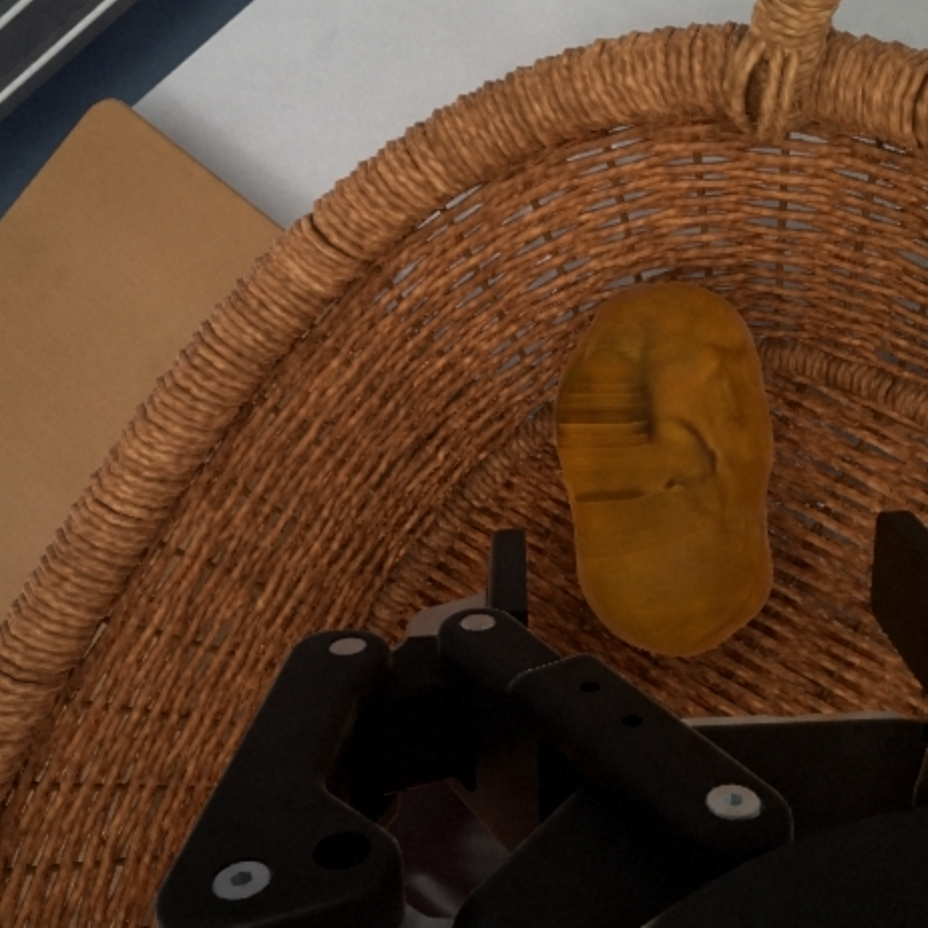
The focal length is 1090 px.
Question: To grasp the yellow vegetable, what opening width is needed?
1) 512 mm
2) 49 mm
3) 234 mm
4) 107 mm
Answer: 2) 49 mm

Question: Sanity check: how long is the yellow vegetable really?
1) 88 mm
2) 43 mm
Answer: 1) 88 mm

